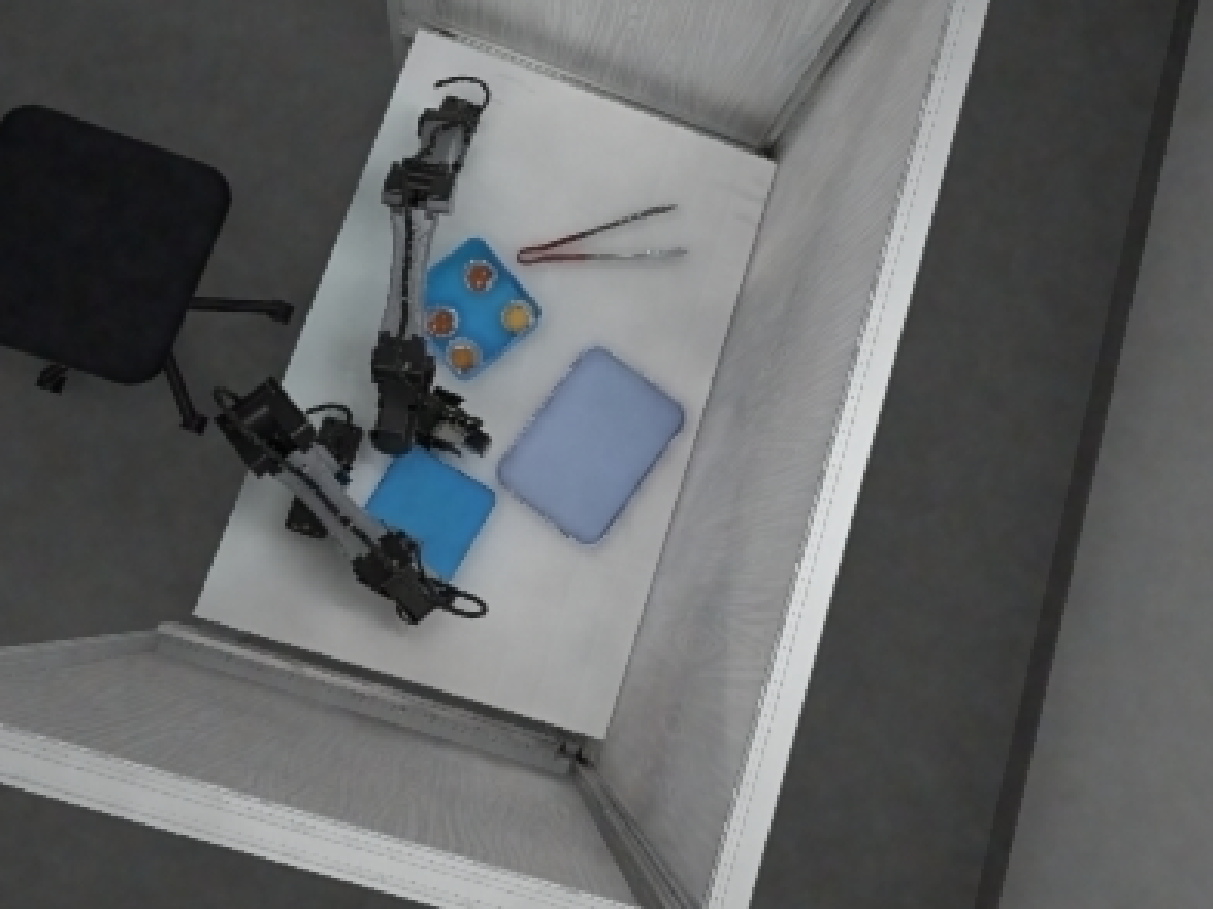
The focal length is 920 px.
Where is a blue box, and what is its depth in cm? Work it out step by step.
Pixel: (468, 310)
Endpoints: (436, 265), (505, 352)
Span in pixels = sqrt((505 - 436)^2 + (352 - 265)^2) = 111 px
Physical span: about 19.3 cm
Distance from the camera = focal length * physical span / span in pixels = 920 * 19.3 / 111 = 160.0 cm
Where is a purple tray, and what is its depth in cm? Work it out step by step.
Pixel: (598, 468)
Endpoints: (539, 516), (646, 374)
Span in pixels = sqrt((646 - 539)^2 + (516 - 374)^2) = 178 px
Physical span: about 31.5 cm
Distance from the camera = focal length * physical span / span in pixels = 920 * 31.5 / 178 = 162.8 cm
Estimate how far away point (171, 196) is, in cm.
180.3
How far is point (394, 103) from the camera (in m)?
1.646
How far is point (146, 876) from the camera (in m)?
2.095
